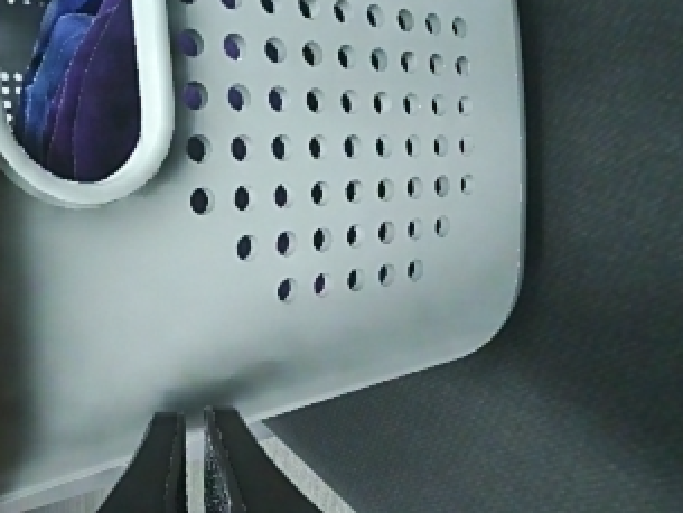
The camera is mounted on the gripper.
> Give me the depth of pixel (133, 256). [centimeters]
around 10.1 cm
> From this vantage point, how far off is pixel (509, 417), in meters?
around 0.216 m
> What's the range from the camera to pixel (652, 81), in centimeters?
around 17.5 cm
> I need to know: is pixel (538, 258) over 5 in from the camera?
yep
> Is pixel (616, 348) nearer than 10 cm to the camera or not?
nope
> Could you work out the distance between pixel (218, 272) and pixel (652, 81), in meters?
around 0.127 m
